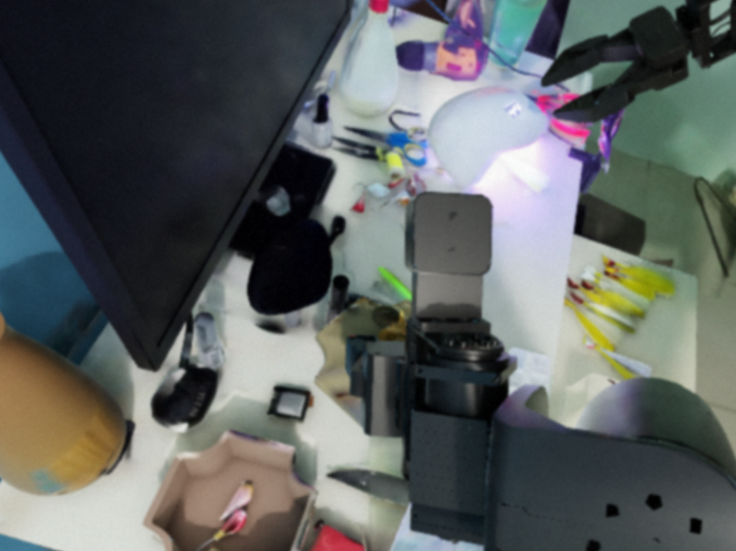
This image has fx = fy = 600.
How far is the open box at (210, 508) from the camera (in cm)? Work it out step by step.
Physical size ≈ 13.4 cm
Edges: (157, 491), (304, 540)
Size in the image = √((304 − 157)² + (540 − 491)²) = 155 px
Distance from the camera = focal length × physical size ÷ size in the image = 600 × 13.4 ÷ 155 = 51.9 cm
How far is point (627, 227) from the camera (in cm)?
170.4
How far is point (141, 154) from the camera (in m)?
0.449
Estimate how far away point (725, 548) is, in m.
0.200
